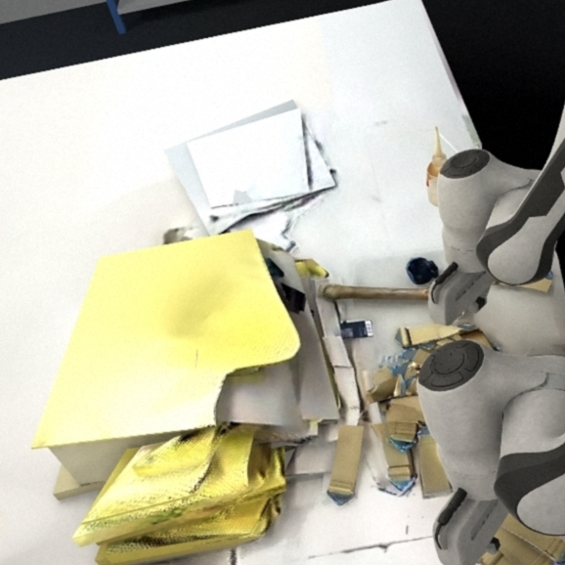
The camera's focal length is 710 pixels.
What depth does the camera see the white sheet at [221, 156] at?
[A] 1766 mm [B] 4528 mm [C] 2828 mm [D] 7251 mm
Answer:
A
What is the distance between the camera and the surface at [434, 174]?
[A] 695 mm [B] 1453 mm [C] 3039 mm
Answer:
B
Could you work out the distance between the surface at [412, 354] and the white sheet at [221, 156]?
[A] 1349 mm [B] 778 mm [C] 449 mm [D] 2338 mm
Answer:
B
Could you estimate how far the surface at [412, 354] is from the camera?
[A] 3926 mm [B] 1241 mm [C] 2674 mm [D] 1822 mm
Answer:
B
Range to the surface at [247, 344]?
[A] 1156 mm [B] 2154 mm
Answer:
A
